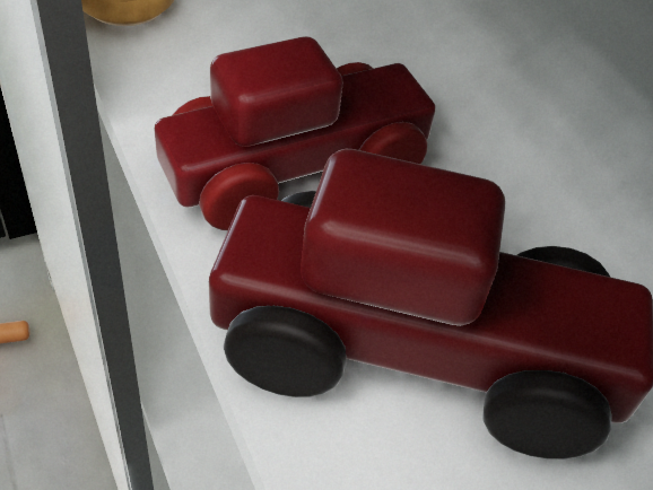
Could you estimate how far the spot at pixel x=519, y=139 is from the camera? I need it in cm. 44.3 centimetres
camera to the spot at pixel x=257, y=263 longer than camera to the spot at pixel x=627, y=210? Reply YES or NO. NO
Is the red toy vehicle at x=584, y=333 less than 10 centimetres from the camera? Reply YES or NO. NO
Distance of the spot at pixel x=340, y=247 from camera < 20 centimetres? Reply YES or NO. NO
